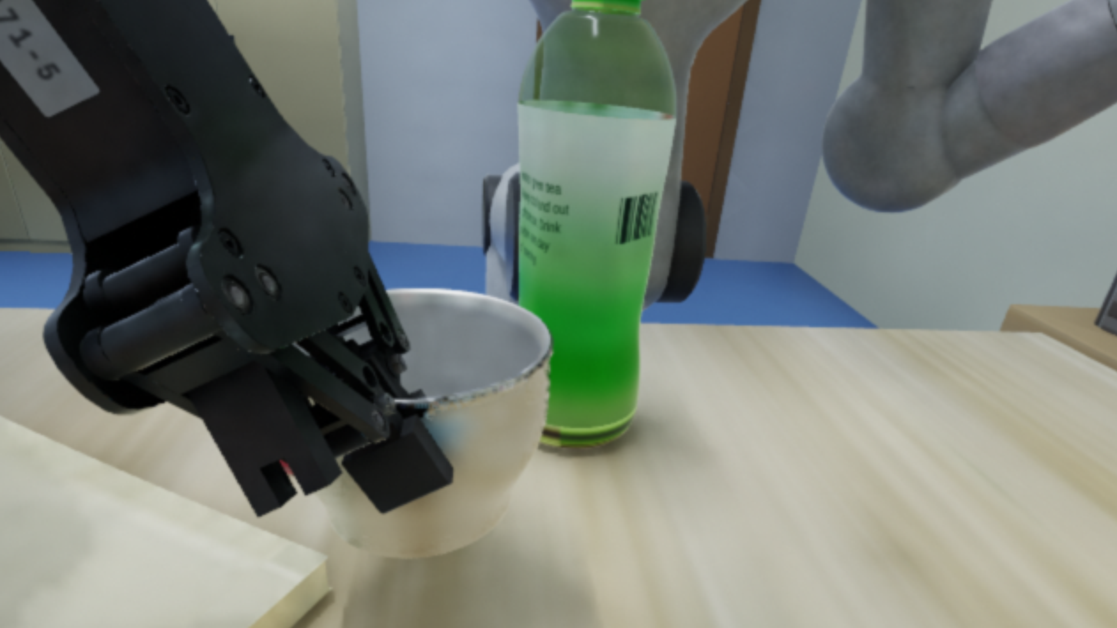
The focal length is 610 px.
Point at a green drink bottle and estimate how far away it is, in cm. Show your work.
Location: (576, 246)
Edges: (519, 219), (656, 219)
Size in pixels = 656 − 519 = 137 px
True size ≈ 6.0 cm
Depth = focal length × true size / size in pixels = 610 × 6.0 / 137 = 26.7 cm
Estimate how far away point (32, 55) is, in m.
0.086
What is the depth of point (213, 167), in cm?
9.5
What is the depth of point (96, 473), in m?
0.228
